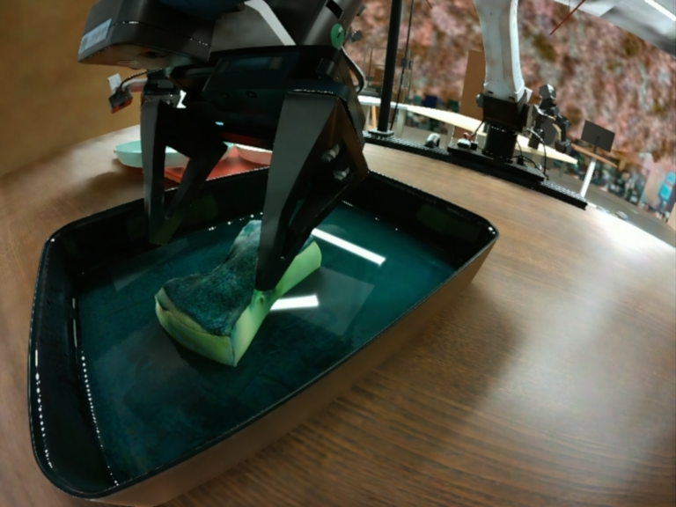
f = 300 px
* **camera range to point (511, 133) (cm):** 44.8
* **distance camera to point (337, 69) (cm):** 10.2
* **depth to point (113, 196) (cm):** 28.9
